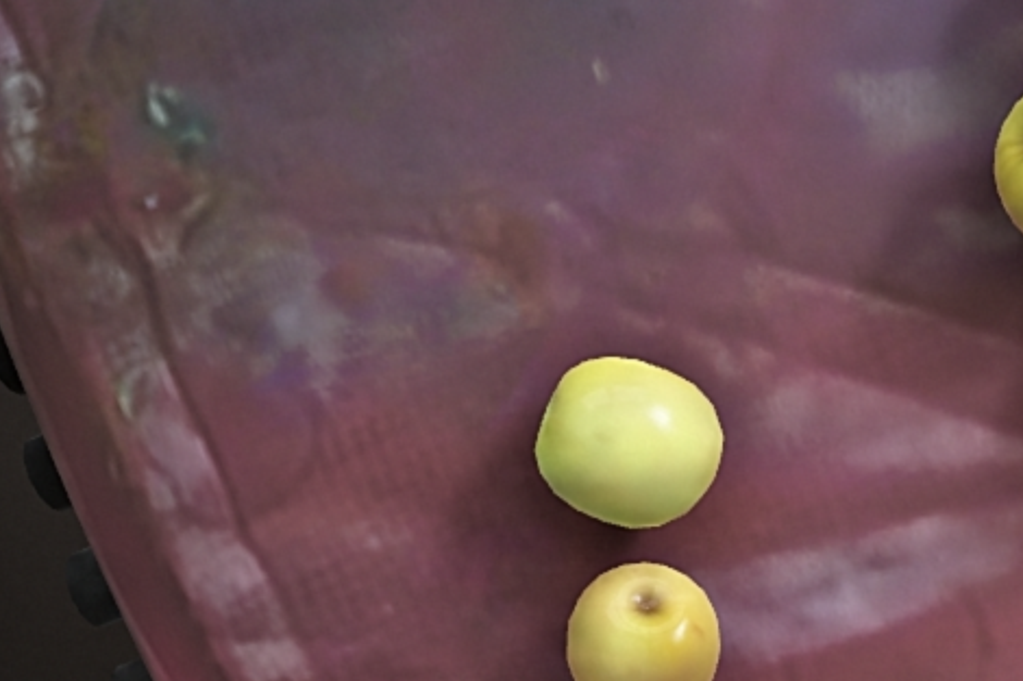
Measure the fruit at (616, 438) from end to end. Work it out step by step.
Physical size ≈ 3.2 cm
Opposite edges: (545, 413), (715, 475)
Size in the image = √((715 − 545)² + (475 − 413)²) = 181 px
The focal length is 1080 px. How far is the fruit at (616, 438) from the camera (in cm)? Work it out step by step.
Distance from the camera = focal length × physical size / size in the image = 1080 × 3.2 / 181 = 19.1 cm
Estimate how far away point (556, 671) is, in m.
0.216
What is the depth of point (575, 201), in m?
0.216
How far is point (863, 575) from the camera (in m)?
0.218
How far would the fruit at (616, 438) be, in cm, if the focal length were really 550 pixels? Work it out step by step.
Distance from the camera = focal length × physical size / size in the image = 550 × 3.2 / 181 = 9.7 cm
